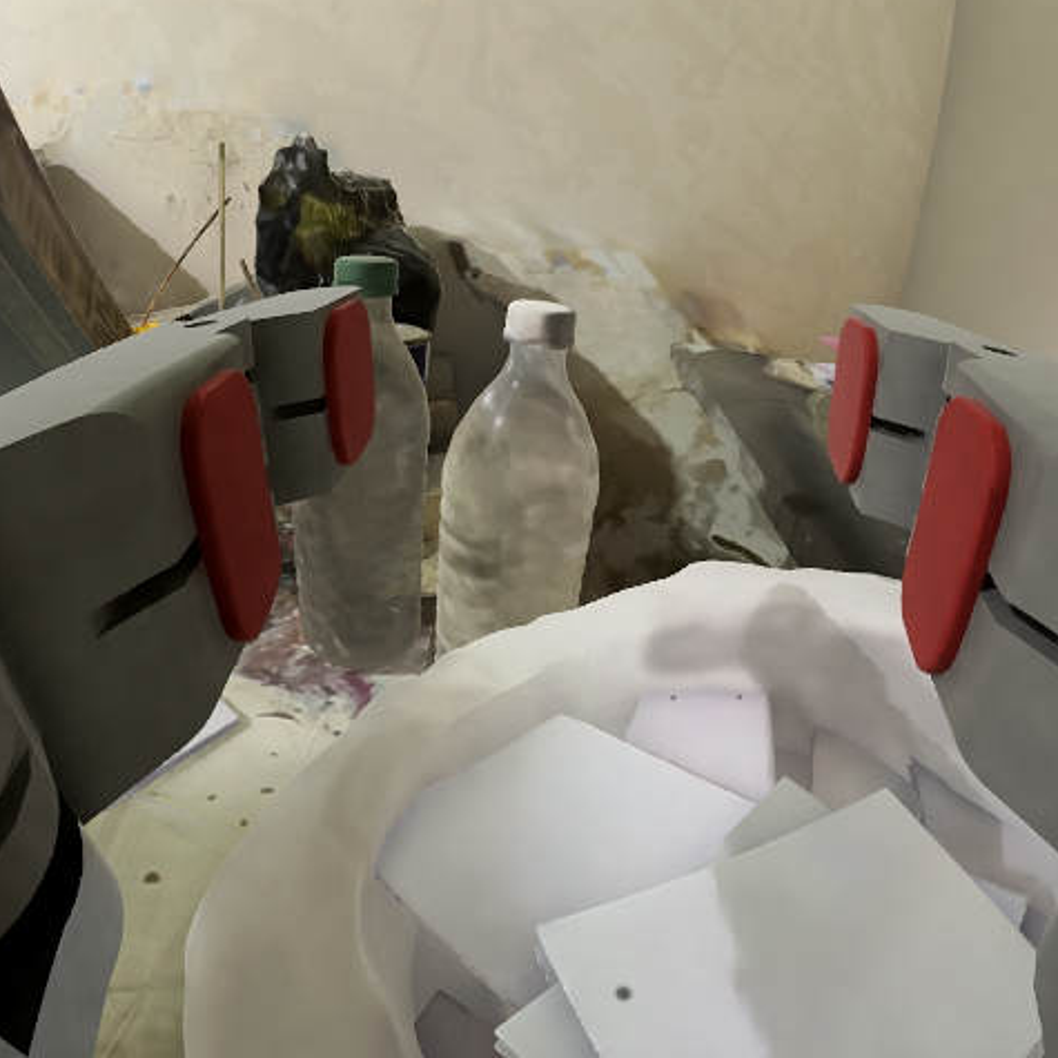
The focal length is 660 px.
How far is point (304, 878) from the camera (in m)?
0.158
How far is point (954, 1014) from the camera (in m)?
0.109
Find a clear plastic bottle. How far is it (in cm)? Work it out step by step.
Location: (511, 495)
Edge pixels: (441, 501), (594, 510)
Size in the image = √((594 - 441)² + (510 - 501)²) = 153 px
True size ≈ 7.1 cm
Distance = focal length × true size / size in the image = 660 × 7.1 / 153 = 30.6 cm
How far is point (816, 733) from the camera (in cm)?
25.2
